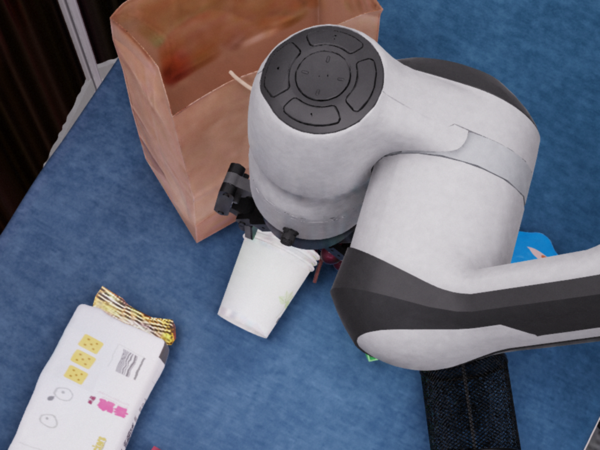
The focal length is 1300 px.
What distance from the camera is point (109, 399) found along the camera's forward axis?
3.932 feet

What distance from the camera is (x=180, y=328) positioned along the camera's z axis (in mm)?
1270

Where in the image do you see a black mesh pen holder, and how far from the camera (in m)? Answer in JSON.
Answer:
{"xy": [460, 371], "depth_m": 1.226}

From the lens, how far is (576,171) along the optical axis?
1326 millimetres

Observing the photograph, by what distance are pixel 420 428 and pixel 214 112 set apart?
0.36m

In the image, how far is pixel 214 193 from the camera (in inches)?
47.96

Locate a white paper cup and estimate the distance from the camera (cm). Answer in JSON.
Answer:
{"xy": [261, 292], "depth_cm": 121.9}

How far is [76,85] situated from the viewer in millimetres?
2005

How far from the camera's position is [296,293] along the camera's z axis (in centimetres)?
128.2

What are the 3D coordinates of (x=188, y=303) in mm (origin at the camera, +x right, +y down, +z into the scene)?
(-109, 77, 1279)

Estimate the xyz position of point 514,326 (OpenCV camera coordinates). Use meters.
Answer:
(0.116, 0.055, 0.706)

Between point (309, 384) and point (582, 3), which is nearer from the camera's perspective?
point (309, 384)

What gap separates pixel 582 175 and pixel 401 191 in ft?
2.00

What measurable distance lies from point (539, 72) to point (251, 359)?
0.43 metres

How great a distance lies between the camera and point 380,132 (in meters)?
0.74

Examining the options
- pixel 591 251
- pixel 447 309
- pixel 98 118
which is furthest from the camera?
pixel 98 118

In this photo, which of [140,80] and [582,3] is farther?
[582,3]

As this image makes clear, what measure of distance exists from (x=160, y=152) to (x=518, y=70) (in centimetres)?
39.9

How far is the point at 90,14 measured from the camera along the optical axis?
1.91 metres
